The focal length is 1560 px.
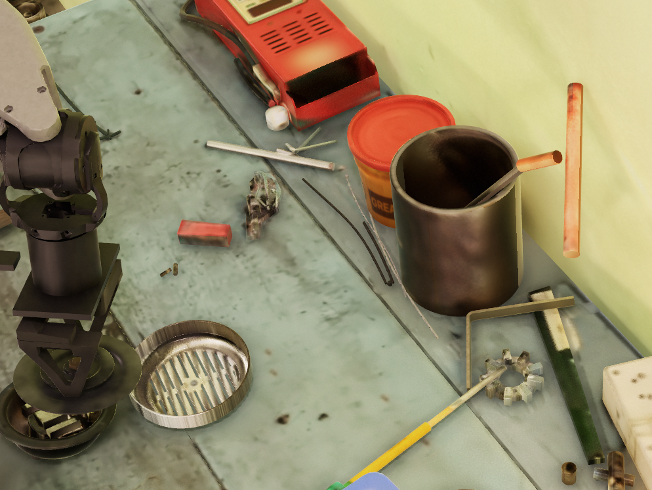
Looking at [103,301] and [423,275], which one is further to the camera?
[423,275]

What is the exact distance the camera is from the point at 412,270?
1.46 metres

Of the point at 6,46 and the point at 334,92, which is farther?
the point at 334,92

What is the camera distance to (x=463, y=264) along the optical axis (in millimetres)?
1422

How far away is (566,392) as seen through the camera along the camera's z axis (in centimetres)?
138.7

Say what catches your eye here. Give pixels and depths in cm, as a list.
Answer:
- round metal grille (185, 336): 148.1 cm
- long dark green bar (553, 335): 143.5 cm

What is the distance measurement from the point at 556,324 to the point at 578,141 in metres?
0.21

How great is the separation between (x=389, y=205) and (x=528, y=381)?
24.6 centimetres

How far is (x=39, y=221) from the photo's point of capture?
1248 mm

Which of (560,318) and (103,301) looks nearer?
(103,301)

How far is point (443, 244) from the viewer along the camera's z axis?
4.616ft

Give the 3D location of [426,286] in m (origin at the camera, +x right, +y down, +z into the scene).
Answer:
(0.094, 0.039, 1.459)

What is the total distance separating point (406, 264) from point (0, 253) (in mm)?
383

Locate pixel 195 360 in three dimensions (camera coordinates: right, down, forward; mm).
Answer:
(-122, 108, 1469)

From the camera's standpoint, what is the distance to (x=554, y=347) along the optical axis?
1.43 meters

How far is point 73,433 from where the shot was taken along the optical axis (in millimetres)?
1391

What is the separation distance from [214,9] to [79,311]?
62.3cm

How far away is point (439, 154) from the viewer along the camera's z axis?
1.48m
